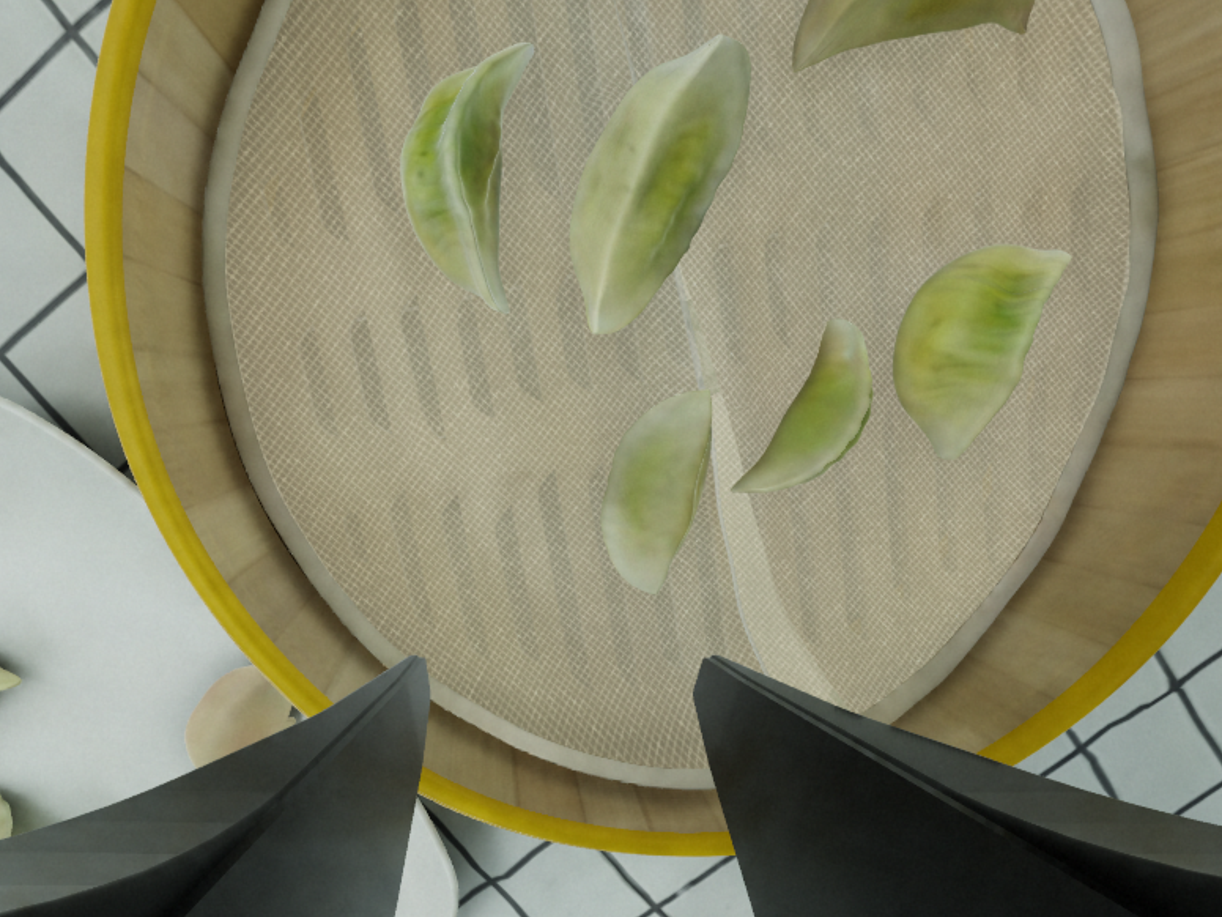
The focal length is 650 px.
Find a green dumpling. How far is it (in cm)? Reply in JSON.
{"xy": [643, 495], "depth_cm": 16.7}
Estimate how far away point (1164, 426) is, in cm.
16.4
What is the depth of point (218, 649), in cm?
20.8
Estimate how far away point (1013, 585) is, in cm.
18.4
